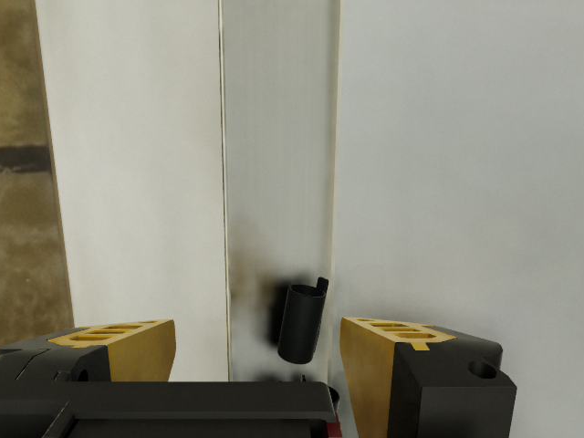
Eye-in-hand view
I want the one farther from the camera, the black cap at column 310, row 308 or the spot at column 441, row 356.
the black cap at column 310, row 308

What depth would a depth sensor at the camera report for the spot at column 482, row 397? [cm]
8.9 centimeters

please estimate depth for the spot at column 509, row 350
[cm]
13.4 centimeters

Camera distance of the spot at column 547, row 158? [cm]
11.8 centimeters

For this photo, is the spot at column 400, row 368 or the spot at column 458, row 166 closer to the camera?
the spot at column 400, row 368

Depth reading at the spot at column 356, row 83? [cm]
16.6 centimeters

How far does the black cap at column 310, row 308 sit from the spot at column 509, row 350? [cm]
7.1 centimeters

